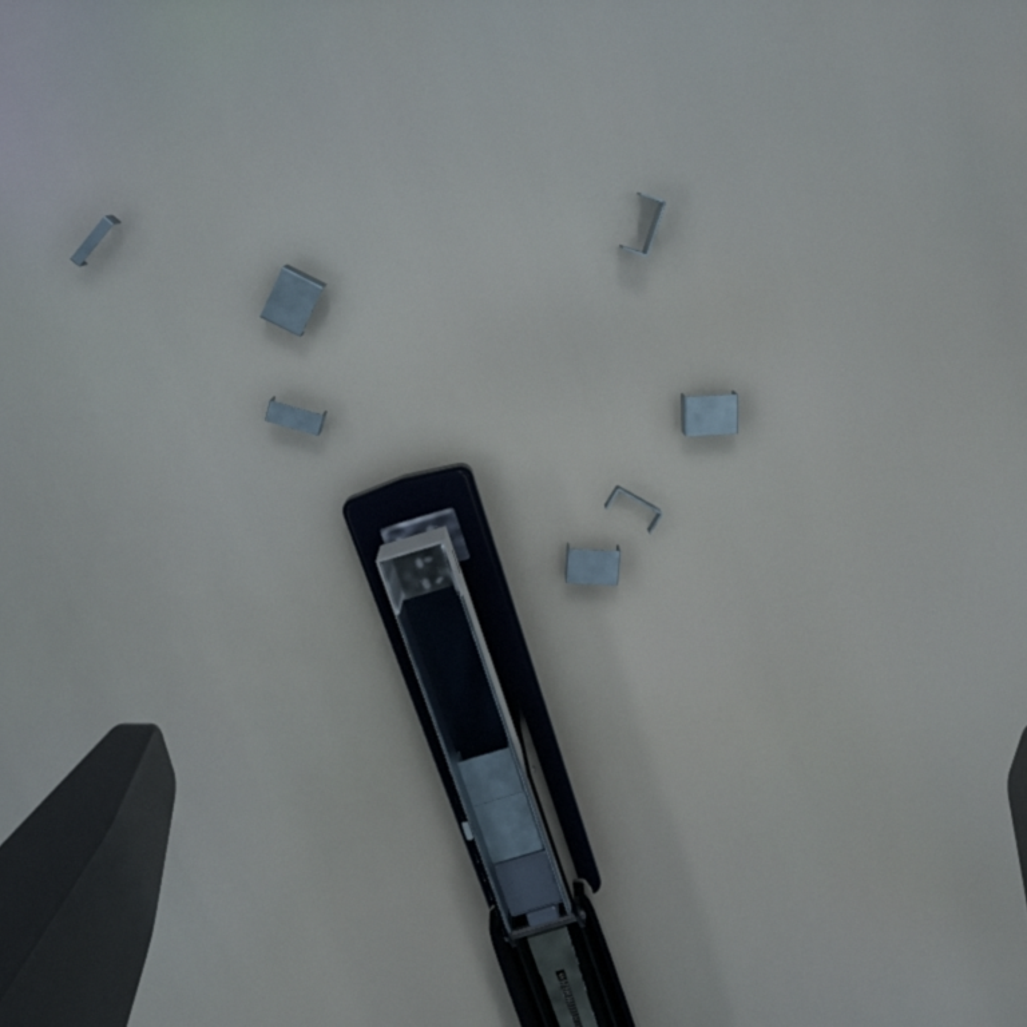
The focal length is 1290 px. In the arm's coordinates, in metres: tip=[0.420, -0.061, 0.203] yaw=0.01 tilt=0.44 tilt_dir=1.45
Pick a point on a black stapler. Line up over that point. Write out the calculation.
Black stapler: at (499, 692)
Spot straight below the gripper: (537, 418)
Error right in the image: about -0.011 m
Error up in the image: about -0.059 m
Image right, in the arm's axes = (cos(yaw), sin(yaw)) = (cos(0.01), sin(0.01)) = (1.000, 0.010)
Image up, in the arm's axes = (-sin(yaw), cos(yaw)) = (-0.010, 1.000)
Move = error right * image right + error up * image up = -0.011 * (1.000, 0.010) + (-0.059) * (-0.010, 1.000) = (-0.010, -0.059) m
New position = tip + move = (0.420, -0.061) + (-0.010, -0.059) = (0.410, -0.120) m
Length of the move = sqrt((-0.010)^2 + (-0.059)^2) = 0.060 m
Lined up already (within 0.02 m)? 0.060 >= 0.02, so no
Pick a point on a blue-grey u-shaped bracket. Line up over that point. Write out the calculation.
Blue-grey u-shaped bracket: at (716, 411)
Spot straight below the gripper: (537, 418)
Error right in the image: about 0.042 m
Error up in the image: about 0.003 m
Image right, in the arm's axes = (cos(yaw), sin(yaw)) = (cos(0.01), sin(0.01)) = (1.000, 0.010)
Image up, in the arm's axes = (-sin(yaw), cos(yaw)) = (-0.010, 1.000)
Move = error right * image right + error up * image up = 0.042 * (1.000, 0.010) + 0.003 * (-0.010, 1.000) = (0.042, 0.003) m
New position = tip + move = (0.420, -0.061) + (0.042, 0.003) = (0.462, -0.058) m
Length of the move = sqrt(0.042^2 + 0.003^2) = 0.042 m
Lined up already (within 0.02 m)? 0.042 >= 0.02, so no
